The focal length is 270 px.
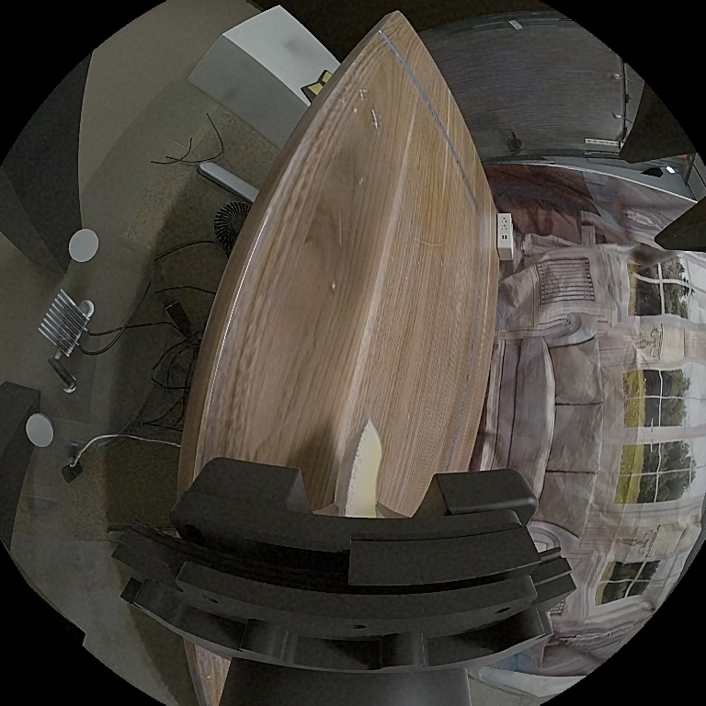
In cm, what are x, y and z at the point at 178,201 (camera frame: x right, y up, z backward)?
(-61.8, 53.6, -73.5)

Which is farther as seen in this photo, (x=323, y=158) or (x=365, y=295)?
(x=365, y=295)

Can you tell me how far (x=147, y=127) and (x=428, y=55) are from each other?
941mm

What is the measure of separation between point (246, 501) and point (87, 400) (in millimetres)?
984

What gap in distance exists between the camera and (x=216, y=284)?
92.2 centimetres

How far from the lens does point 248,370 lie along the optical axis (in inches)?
5.22

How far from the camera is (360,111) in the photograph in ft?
0.565

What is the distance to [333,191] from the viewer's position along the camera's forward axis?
163 millimetres

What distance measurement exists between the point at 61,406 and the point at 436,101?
1206 mm

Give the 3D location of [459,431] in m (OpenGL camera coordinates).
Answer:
(0.210, -0.155, -0.501)

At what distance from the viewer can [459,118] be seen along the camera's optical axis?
1.349 ft

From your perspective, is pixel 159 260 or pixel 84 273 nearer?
pixel 84 273

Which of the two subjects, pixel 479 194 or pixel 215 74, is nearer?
pixel 479 194

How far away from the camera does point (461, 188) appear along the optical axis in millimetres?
396

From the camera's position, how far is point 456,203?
374mm

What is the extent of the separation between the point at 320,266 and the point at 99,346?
0.886 m

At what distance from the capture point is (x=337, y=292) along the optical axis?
0.590ft
